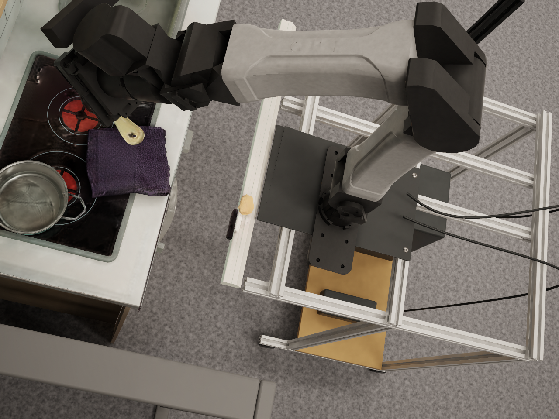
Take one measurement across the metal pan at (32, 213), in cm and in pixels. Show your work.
True size ≈ 9.4 cm
Edge pixels: (43, 162), (43, 231)
Apparent size = 231 - 162 = 69 px
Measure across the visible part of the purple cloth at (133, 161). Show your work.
True size ≈ 11.3 cm
Edge pixels: (86, 164), (167, 159)
Apparent size = √((167 - 86)² + (164 - 159)²) = 81 px
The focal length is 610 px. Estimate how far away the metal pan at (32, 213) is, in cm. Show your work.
Distance = focal length · true size / apparent size = 610 · 9.4 / 69 = 83.1 cm
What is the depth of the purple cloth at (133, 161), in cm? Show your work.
Distance = focal length · true size / apparent size = 610 · 11.3 / 81 = 85.1 cm
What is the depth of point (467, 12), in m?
2.026
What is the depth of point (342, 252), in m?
0.936
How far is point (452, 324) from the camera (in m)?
1.691
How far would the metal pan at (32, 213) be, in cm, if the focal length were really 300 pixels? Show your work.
Distance = focal length · true size / apparent size = 300 · 9.4 / 69 = 40.9 cm
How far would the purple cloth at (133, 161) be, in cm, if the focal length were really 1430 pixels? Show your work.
Distance = focal length · true size / apparent size = 1430 · 11.3 / 81 = 199.5 cm
